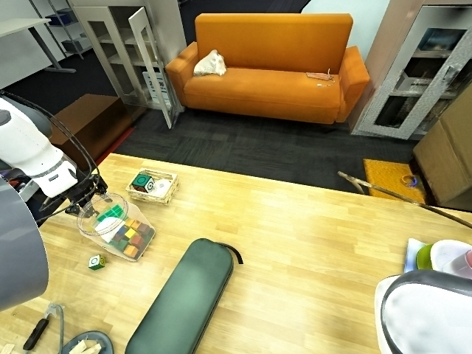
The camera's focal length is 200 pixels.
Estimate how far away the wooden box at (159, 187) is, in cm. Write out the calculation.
Actual size ~ 17.2 cm
Endpoints: (131, 181), (176, 191)
Apparent size = sqrt((176 - 131)**2 + (191 - 181)**2) = 46 px
Distance from the camera = focal length * actual size / apparent size = 200 * 17.2 / 46 = 74.8 cm
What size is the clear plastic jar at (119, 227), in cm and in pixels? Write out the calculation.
Actual size ~ 20.9 cm
Endpoints: (85, 205), (148, 245)
Apparent size = sqrt((148 - 85)**2 + (245 - 205)**2) = 75 px
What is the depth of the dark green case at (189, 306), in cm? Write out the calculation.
Actual size ~ 13.7 cm
Endpoints: (161, 289), (210, 320)
Apparent size = sqrt((210 - 161)**2 + (320 - 289)**2) = 58 px
Distance from the camera = focal length * actual size / apparent size = 200 * 13.7 / 58 = 47.2 cm
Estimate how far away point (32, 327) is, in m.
0.52
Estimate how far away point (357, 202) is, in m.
0.71
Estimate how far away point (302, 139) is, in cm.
203.0
